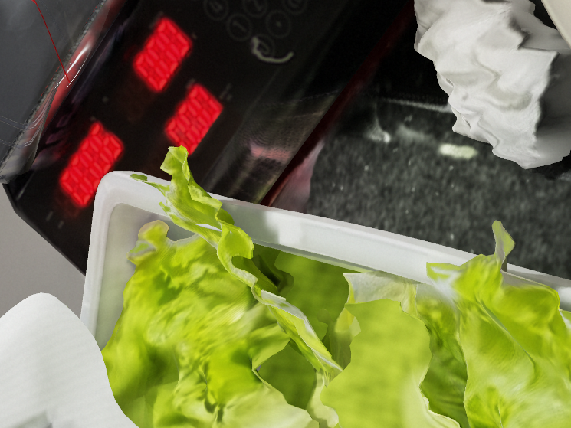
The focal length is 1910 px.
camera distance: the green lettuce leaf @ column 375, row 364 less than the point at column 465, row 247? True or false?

true

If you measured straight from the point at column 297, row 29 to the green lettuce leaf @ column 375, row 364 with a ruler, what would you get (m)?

0.267 m

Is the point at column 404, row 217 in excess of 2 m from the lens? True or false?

false

